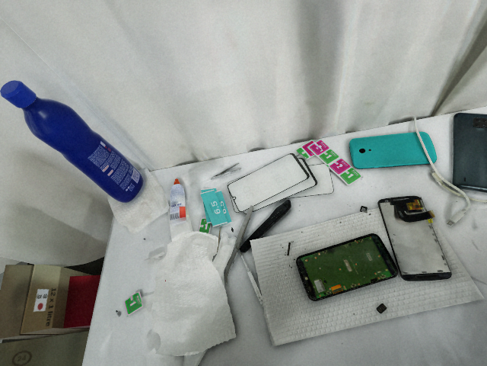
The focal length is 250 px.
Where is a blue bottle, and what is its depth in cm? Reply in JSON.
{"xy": [116, 178], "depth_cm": 50.3}
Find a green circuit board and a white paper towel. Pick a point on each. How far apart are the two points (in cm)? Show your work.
Green circuit board: at (334, 271), depth ≈ 39.4 cm
White paper towel: at (177, 316), depth ≈ 41.4 cm
Difference in the image plane ≈ 26.3 cm
Depth difference = 41.4 − 39.4 = 2.0 cm
Total distance = √(difference in the image plane² + depth difference²) = √(26.3² + 2.0²) = 26.4 cm
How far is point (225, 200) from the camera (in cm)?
51.1
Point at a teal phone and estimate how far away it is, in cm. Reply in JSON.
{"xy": [364, 155], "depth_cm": 47.9}
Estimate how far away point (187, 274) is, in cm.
44.1
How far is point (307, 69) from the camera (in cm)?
41.2
